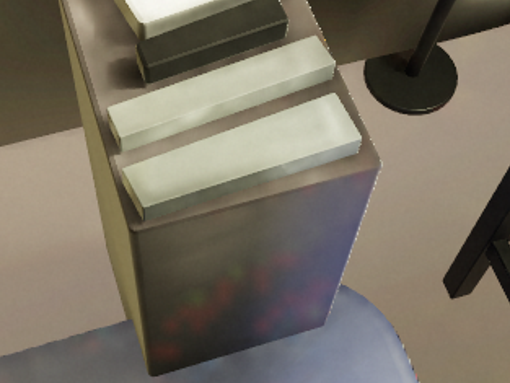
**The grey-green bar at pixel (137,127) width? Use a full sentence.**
The width of the grey-green bar at pixel (137,127) is 34 millimetres.

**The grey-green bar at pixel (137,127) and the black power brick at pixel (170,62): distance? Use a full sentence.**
The grey-green bar at pixel (137,127) and the black power brick at pixel (170,62) sit about 60 millimetres from each other.

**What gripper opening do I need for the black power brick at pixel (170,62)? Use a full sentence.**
To fit around the black power brick at pixel (170,62), the fingers should spread 33 millimetres.

